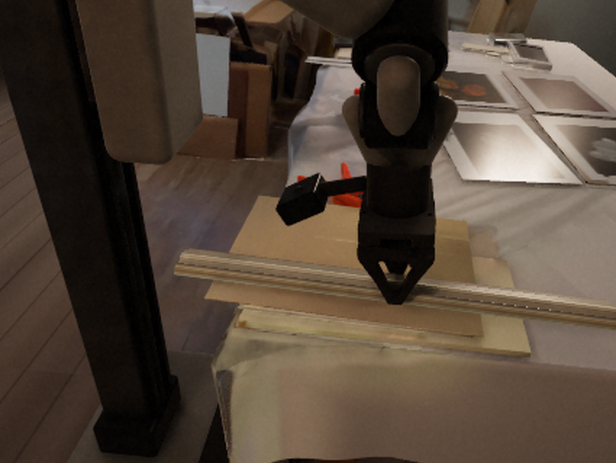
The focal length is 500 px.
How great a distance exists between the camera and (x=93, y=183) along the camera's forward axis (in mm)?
776

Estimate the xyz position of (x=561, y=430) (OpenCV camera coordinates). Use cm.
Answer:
(27.6, 21.5, 52.6)

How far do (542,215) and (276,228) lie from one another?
38.9 centimetres

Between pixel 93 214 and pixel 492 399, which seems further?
pixel 93 214

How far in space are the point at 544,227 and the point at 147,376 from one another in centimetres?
80.0

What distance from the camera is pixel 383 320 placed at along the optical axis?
0.505m

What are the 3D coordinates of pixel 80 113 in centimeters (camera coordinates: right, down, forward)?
(-31.2, -16.4, 71.4)

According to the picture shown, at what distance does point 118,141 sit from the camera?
0.689 metres

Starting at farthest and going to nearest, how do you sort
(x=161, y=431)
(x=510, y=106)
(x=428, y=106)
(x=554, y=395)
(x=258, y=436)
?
(x=161, y=431) > (x=510, y=106) > (x=258, y=436) > (x=554, y=395) > (x=428, y=106)

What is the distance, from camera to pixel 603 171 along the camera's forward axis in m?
0.811

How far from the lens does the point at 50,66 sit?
26.66 inches

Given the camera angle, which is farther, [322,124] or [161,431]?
[161,431]

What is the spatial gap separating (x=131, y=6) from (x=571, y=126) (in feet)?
2.772

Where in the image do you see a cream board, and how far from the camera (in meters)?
(503, 334), 0.497 meters

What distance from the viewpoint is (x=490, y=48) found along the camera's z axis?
57.75 inches

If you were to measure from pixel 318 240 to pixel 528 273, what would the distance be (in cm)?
26.1

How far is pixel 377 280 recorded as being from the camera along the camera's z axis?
0.460m

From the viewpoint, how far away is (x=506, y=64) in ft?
4.423
